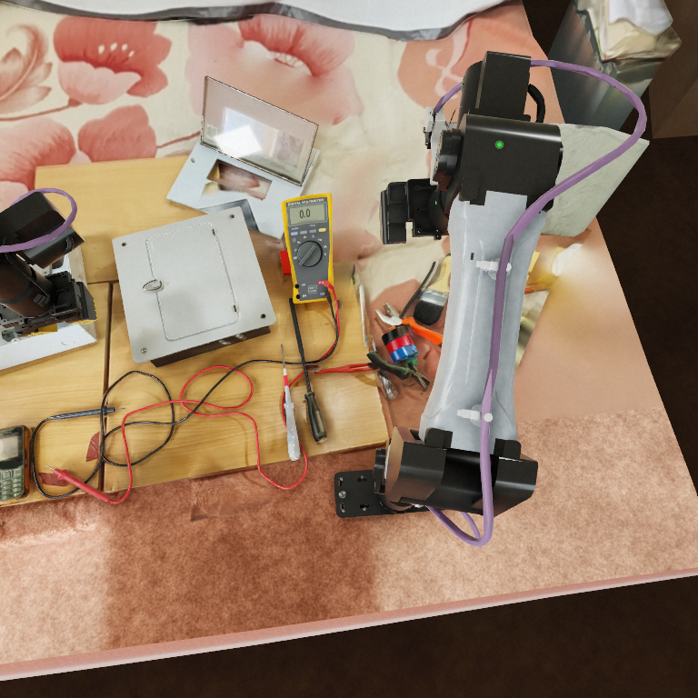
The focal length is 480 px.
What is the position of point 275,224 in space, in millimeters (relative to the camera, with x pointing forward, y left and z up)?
(968, 149, 253)

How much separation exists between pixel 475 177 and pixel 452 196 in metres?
0.026

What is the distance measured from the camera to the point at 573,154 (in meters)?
0.999

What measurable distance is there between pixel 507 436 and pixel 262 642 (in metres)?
0.629

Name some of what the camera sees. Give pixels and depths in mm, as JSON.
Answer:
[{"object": "yellow multimeter", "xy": [312, 254], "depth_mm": 856}, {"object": "grey box cover", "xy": [225, 284], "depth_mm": 847}]

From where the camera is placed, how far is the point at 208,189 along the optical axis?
993 mm

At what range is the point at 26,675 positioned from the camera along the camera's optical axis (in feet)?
2.362

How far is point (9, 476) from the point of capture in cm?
74.3

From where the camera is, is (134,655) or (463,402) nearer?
(463,402)

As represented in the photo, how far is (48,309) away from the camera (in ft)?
2.040

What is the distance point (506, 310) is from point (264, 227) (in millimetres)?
732

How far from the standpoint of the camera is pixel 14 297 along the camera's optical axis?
0.579 m

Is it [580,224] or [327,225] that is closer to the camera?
[327,225]

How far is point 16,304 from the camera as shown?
0.579m

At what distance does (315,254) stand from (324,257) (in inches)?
0.64

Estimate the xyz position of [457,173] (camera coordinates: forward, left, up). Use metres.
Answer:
(0.338, -0.077, 0.125)

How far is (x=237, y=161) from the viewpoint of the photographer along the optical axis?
1022mm

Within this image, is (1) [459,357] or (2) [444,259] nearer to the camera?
(1) [459,357]
